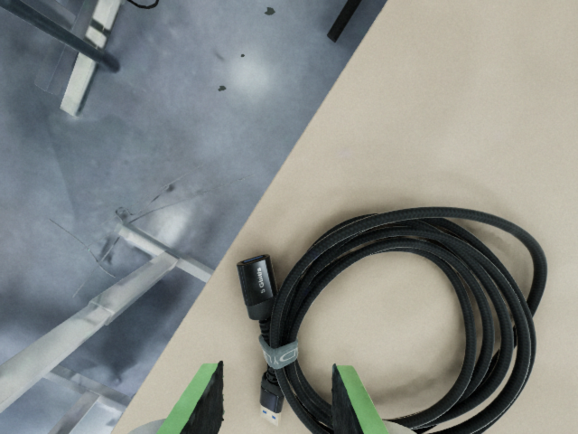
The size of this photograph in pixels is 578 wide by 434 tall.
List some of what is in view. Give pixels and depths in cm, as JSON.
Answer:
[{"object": "black coiled usb cable", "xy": [275, 386], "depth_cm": 11.6}]

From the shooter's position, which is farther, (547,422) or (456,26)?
(547,422)

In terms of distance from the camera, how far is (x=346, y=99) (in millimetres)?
98

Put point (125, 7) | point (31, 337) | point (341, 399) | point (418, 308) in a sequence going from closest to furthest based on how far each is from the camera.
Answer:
point (341, 399), point (418, 308), point (125, 7), point (31, 337)

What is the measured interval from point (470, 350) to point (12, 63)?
1.55 meters

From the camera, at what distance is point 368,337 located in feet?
0.41

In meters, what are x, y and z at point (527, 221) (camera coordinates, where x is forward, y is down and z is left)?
(0.110, 0.003, -0.122)

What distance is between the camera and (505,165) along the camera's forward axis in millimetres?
104

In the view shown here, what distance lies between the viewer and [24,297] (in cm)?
106.5

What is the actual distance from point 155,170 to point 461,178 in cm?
109.1

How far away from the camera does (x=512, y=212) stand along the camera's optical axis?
0.358 feet

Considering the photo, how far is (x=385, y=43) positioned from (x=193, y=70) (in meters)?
1.02

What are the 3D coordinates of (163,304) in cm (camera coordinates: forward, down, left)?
(108.5, 43.7, 63.2)

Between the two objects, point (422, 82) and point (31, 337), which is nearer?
point (422, 82)

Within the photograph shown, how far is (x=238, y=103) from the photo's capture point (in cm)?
89.7

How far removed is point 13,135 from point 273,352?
1464mm

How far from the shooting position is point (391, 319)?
0.12m

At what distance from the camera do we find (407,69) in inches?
3.76
